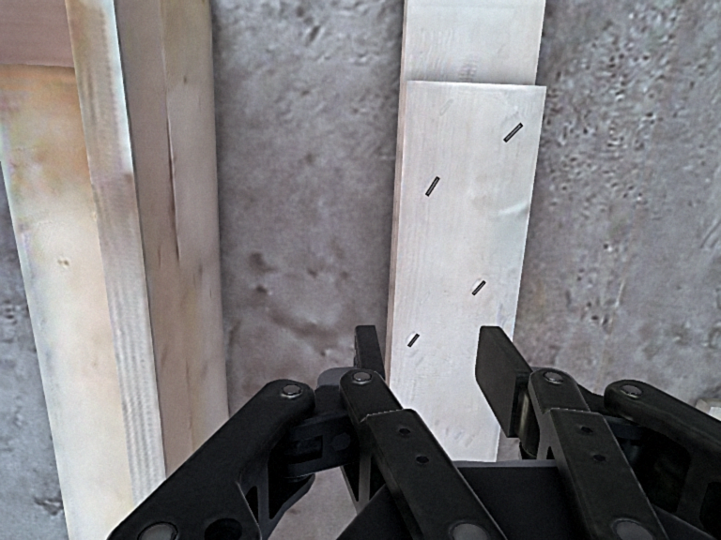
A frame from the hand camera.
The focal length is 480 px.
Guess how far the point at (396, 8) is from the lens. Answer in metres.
0.279 meters
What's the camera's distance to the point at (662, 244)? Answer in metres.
0.323 meters
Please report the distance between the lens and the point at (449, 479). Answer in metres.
0.082 meters
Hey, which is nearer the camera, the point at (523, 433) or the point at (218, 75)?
the point at (523, 433)
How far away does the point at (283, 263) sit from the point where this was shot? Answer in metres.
0.316 meters
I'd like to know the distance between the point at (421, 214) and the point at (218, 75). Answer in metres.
0.147 meters
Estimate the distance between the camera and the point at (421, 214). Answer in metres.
0.274 meters
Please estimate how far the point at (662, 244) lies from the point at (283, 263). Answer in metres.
0.256 meters
